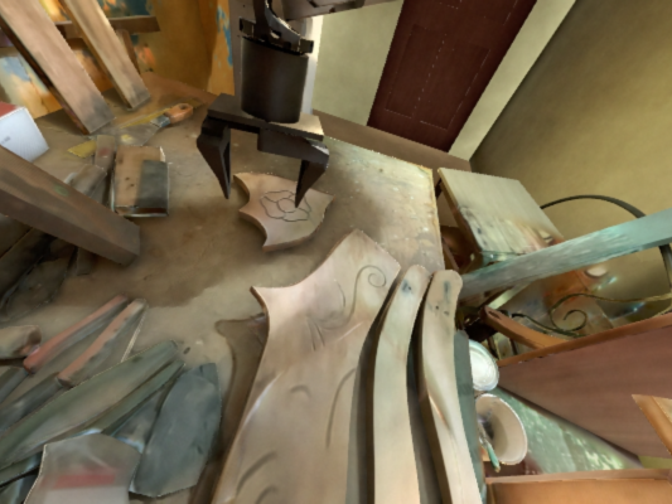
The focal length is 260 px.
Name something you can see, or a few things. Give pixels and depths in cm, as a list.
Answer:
- carved wooden panel (327,310): 32.8 cm
- curved wooden strip (433,379): 30.2 cm
- sanding block (144,190): 41.4 cm

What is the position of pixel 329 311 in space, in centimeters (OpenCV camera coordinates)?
(-0.8, 7.6, 32.9)

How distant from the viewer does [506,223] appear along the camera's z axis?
0.875 metres

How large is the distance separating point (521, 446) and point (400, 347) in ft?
1.350

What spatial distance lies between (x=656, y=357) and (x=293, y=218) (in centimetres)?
56.9

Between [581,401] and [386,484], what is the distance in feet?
1.812

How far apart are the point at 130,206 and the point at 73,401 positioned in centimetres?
26.6

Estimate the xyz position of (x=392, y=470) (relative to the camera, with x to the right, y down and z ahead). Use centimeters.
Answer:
(5.3, 20.4, 24.2)

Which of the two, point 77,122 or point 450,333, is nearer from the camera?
point 450,333

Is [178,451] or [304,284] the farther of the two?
[304,284]

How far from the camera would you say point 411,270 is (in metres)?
0.417

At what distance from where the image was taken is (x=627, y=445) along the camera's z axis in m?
0.588

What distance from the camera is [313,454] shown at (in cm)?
23.1

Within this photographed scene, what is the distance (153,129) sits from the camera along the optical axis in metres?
0.526

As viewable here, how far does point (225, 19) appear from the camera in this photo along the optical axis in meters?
1.121

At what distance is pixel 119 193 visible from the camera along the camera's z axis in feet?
1.309

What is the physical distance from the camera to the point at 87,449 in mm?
212

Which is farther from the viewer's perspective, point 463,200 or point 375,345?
point 463,200
